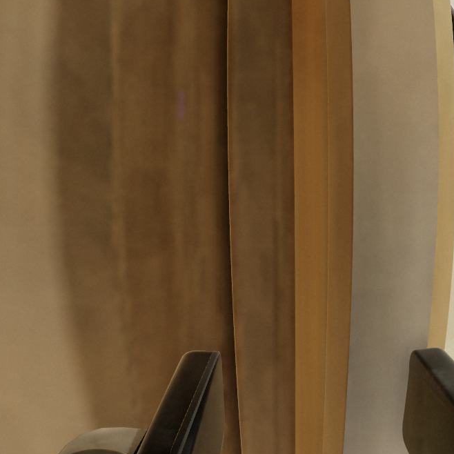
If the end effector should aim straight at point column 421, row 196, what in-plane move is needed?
2 centimetres right and 4 centimetres up
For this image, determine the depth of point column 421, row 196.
approx. 9 centimetres
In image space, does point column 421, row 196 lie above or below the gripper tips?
above
